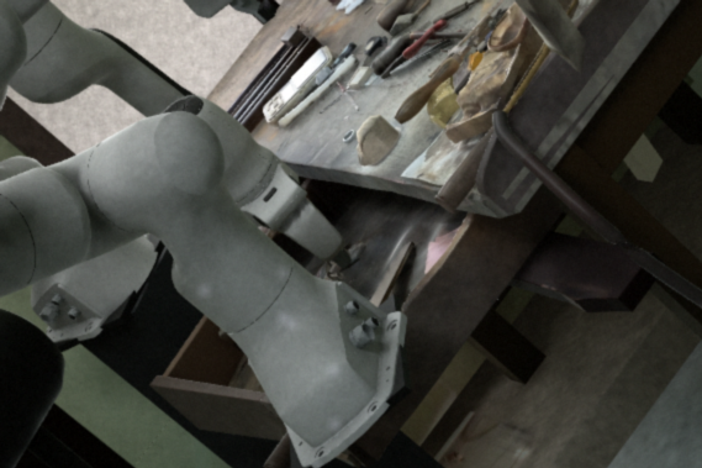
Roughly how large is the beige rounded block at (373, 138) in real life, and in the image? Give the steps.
Real size ≈ 5.8 cm
Opposite edges: (357, 155), (389, 123)
Size in the image = √((389 − 357)² + (155 − 123)²) = 45 px
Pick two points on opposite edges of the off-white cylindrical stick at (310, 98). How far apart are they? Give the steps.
Real size ≈ 14.2 cm
Opposite edges: (280, 127), (356, 57)
Size in the image = √((356 − 280)² + (127 − 57)²) = 103 px
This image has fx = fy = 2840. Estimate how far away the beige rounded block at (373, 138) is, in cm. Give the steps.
Distance from the camera = focal length × real size ÷ size in the image = 2840 × 5.8 ÷ 45 = 366.0 cm
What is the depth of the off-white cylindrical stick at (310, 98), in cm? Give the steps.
Distance from the camera = focal length × real size ÷ size in the image = 2840 × 14.2 ÷ 103 = 391.5 cm
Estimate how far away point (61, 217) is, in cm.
291.1
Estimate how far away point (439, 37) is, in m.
3.62
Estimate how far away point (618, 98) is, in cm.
327.1
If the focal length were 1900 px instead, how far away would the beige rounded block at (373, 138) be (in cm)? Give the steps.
Distance from the camera = focal length × real size ÷ size in the image = 1900 × 5.8 ÷ 45 = 244.9 cm
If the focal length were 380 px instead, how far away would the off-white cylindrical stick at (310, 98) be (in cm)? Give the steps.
Distance from the camera = focal length × real size ÷ size in the image = 380 × 14.2 ÷ 103 = 52.4 cm
